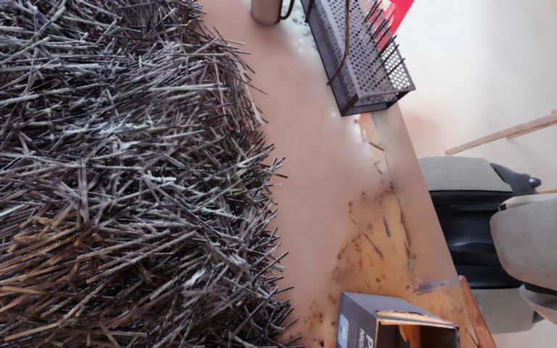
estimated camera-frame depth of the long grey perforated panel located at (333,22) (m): 0.43
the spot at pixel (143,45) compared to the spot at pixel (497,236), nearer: spot at pixel (143,45)
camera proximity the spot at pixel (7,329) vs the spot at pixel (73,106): spot at pixel (7,329)
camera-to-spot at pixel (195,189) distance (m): 0.27
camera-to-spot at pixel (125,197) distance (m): 0.23
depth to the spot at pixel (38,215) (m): 0.20
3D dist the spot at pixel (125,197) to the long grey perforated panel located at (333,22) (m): 0.51
